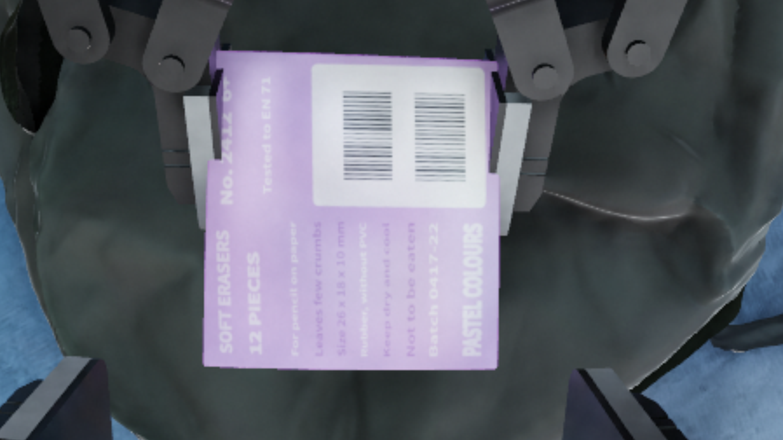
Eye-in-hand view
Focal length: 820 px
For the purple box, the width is 2.4 inches.
